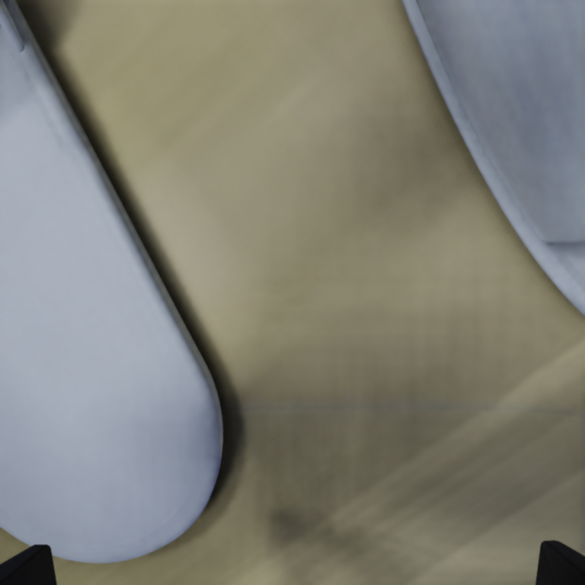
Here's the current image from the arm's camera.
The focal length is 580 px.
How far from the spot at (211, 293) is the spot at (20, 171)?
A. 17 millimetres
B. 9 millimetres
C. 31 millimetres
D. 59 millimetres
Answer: D.
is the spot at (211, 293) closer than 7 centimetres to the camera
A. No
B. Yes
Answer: A.
